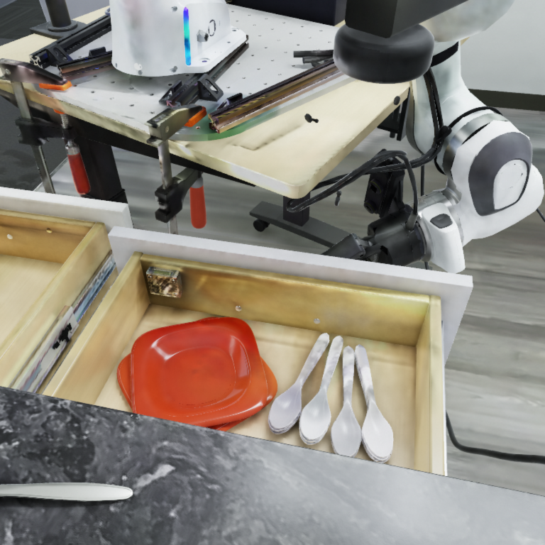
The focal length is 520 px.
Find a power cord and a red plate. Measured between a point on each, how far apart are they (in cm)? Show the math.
Power cord: at (512, 457), depth ≈ 54.9 cm
Red plate: at (169, 386), depth ≈ 59.7 cm
Gap in the image plane ≈ 37.9 cm
Depth gap = 59.7 − 54.9 = 4.8 cm
Distance = √(gap in the image plane² + depth gap²) = √(37.9² + 4.8²) = 38.2 cm
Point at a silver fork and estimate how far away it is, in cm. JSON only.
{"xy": [74, 490], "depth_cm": 35.2}
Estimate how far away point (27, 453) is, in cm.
37.9
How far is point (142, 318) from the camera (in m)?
0.681
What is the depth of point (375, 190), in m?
0.712
